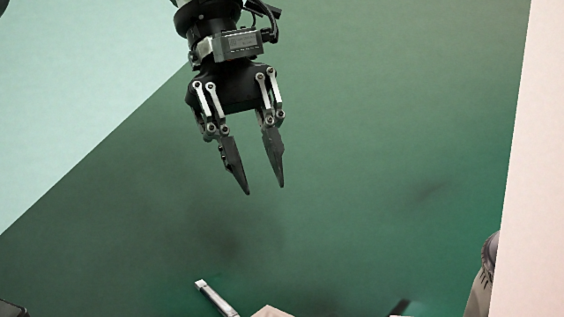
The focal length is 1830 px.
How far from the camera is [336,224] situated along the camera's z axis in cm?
187.7

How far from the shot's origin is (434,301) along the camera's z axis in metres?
1.75

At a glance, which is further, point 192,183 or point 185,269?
point 192,183

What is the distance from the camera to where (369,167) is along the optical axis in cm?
198.0

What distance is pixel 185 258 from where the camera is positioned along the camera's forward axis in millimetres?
1816

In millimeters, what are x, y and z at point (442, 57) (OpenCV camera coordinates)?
(195, -123, 2216)

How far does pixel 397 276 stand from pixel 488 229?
133mm

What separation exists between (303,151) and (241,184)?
0.25 m

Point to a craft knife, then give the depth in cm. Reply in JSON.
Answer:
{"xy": [228, 310], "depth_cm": 172.9}

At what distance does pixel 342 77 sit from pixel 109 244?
1.471 feet

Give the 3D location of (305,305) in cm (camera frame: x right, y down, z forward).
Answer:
(2.2, 14.1, 174.6)

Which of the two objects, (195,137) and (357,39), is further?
(357,39)

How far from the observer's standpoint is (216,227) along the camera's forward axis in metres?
1.87

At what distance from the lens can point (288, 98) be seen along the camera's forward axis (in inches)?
83.42

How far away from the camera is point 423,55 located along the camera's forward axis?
2220mm

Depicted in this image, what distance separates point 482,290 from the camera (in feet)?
5.17

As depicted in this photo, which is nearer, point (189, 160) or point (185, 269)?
point (185, 269)

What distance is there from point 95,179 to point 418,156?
0.35 metres
